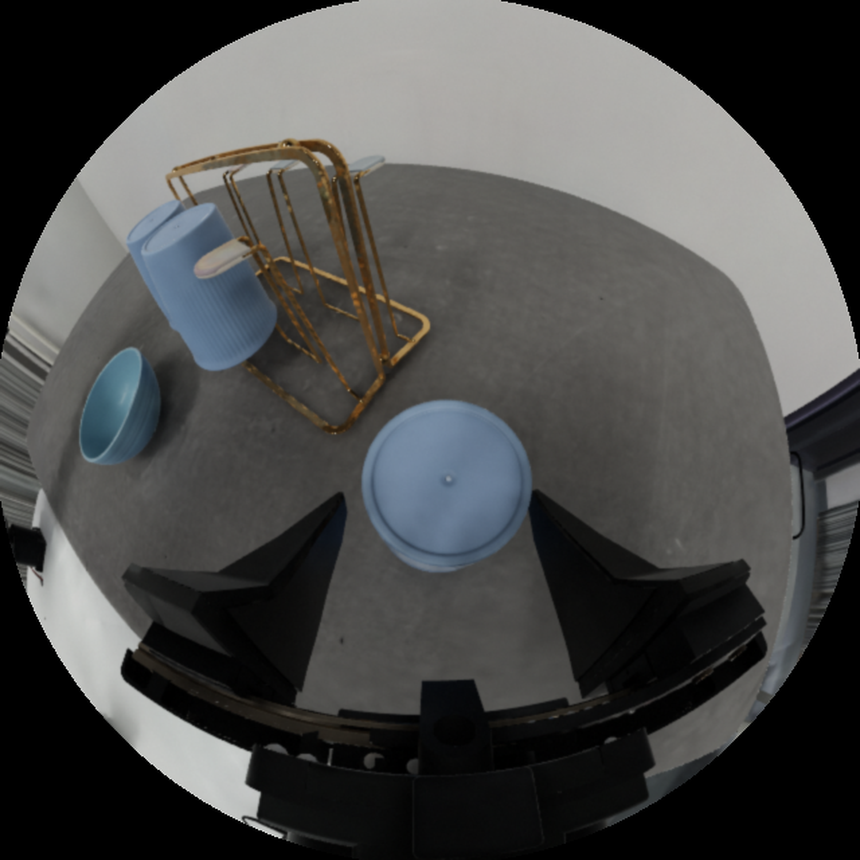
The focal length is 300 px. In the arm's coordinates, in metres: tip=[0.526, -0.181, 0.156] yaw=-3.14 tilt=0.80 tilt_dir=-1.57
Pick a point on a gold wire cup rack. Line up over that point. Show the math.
Gold wire cup rack: pixel (332, 208)
Going straight down, the gripper lands at: (436, 519)
Gap right in the image ≈ -0.042 m
Gap up in the image ≈ 0.100 m
Image right, in the arm's axes = (cos(yaw), sin(yaw)) = (cos(-3.14), sin(-3.14)) = (-1.000, -0.002)
Image up, in the arm's axes = (-sin(yaw), cos(yaw)) = (0.002, -1.000)
Move = gap right · image right + gap up · image up = -0.042 · (-1.000, -0.002) + 0.100 · (0.002, -1.000) = (0.042, -0.100) m
New position = tip + move = (0.526, -0.181) + (0.042, -0.100) = (0.568, -0.281) m
Length of the move = √(0.042² + (-0.100)²) = 0.108 m
Lined up before the move (within 0.02 m)? 0.108 ≥ 0.02, so no
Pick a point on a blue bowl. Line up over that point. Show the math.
Blue bowl: pixel (126, 429)
Going straight down, the gripper lands at: (436, 519)
Gap right in the image ≈ -0.259 m
Gap up in the image ≈ 0.045 m
Image right, in the arm's axes = (cos(yaw), sin(yaw)) = (cos(-3.14), sin(-3.14)) = (-1.000, -0.002)
Image up, in the arm's axes = (-sin(yaw), cos(yaw)) = (0.002, -1.000)
Move = gap right · image right + gap up · image up = -0.259 · (-1.000, -0.002) + 0.045 · (0.002, -1.000) = (0.259, -0.044) m
New position = tip + move = (0.526, -0.181) + (0.259, -0.044) = (0.785, -0.225) m
Length of the move = √(0.259² + (-0.044)²) = 0.263 m
Lined up before the move (within 0.02 m)? 0.263 ≥ 0.02, so no
